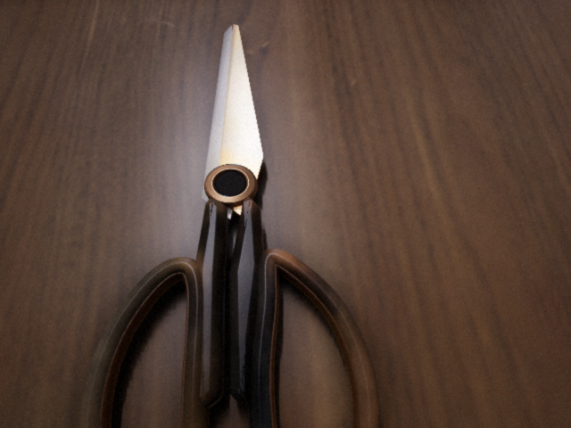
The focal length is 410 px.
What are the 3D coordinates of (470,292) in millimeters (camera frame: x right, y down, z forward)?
(71, 30, 157)

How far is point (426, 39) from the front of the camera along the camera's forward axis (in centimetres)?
21.8

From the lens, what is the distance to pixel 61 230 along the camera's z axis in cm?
16.8

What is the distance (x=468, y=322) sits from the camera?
0.152 m

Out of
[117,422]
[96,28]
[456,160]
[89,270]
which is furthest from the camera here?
[96,28]

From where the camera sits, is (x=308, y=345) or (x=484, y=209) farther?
(x=484, y=209)

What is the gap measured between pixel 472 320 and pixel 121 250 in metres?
0.138

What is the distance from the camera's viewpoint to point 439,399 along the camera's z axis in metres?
0.140

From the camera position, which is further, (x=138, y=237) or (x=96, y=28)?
(x=96, y=28)

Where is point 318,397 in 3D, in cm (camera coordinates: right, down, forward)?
(1.1, 6.3, 14.0)

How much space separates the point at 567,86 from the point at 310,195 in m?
0.145

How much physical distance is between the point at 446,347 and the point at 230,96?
0.455 ft

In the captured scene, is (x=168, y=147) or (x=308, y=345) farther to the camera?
(x=168, y=147)

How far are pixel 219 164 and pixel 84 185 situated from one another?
0.196 ft

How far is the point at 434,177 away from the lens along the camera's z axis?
18.0 centimetres

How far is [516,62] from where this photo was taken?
211mm

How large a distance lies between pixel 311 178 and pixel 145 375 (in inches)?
3.97

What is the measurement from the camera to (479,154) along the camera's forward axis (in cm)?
18.5

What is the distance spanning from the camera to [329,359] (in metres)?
0.146

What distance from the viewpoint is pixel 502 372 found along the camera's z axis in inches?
5.67

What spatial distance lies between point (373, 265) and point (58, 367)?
0.121 m

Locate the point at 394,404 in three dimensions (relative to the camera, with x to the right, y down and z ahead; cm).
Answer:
(3.7, 6.5, 13.9)

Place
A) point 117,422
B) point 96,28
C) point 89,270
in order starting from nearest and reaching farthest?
point 117,422 → point 89,270 → point 96,28
